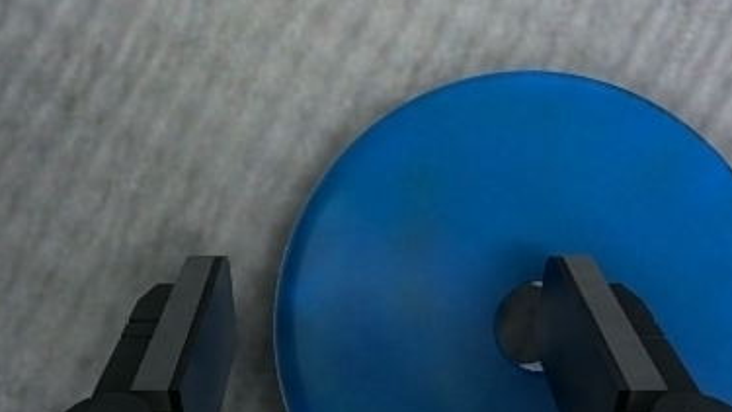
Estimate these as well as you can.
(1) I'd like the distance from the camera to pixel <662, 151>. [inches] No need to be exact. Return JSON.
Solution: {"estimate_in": 6}
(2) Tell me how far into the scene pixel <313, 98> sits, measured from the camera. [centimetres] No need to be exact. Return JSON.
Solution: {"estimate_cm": 15}
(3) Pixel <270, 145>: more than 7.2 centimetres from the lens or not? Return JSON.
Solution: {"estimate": true}
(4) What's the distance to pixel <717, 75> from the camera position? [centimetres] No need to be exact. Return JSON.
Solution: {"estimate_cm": 16}
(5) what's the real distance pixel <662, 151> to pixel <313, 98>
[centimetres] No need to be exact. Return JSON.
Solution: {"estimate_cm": 7}
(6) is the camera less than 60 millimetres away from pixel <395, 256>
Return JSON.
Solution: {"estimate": false}
